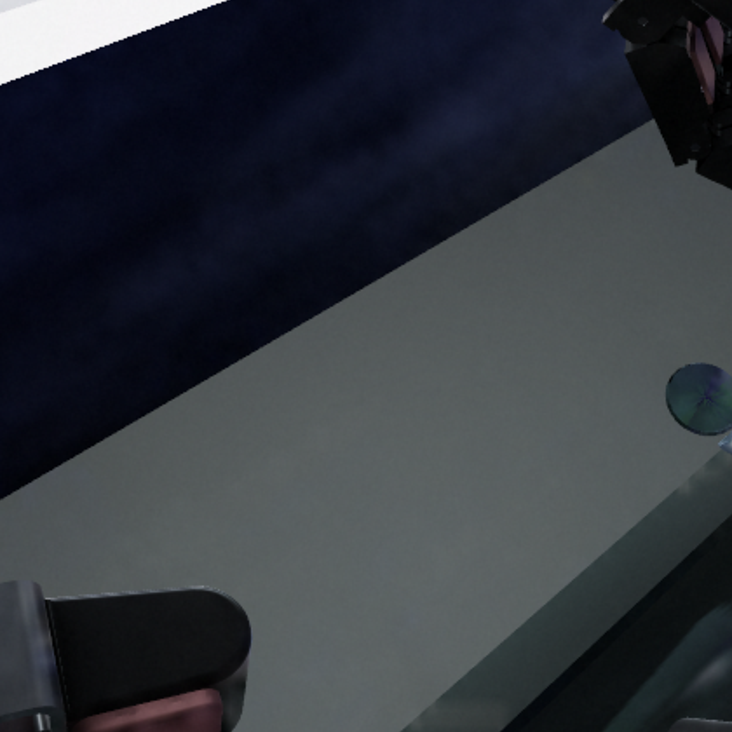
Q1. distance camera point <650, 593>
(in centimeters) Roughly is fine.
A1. 110 cm

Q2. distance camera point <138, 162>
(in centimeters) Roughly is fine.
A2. 56 cm

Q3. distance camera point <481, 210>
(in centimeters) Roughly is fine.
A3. 121 cm

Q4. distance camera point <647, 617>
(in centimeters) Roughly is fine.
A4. 106 cm

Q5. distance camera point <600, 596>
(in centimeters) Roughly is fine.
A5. 126 cm

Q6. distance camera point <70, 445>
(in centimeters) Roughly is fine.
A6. 95 cm

